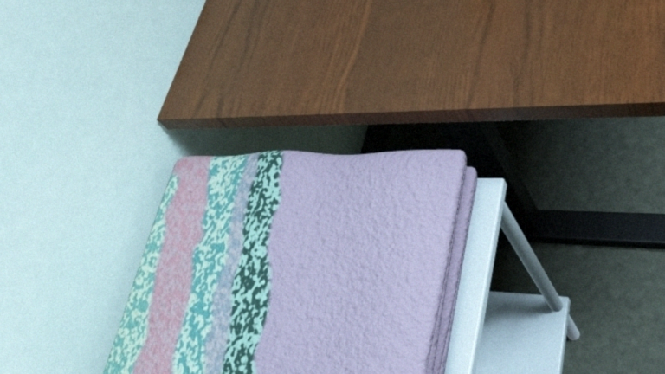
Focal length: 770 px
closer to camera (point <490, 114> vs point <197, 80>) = Point <490, 114>
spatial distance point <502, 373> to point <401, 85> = 25 in
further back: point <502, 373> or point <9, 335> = Point <502, 373>
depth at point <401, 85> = 42 in
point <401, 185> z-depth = 40 in
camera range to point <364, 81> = 43 in
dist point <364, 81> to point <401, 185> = 7 in
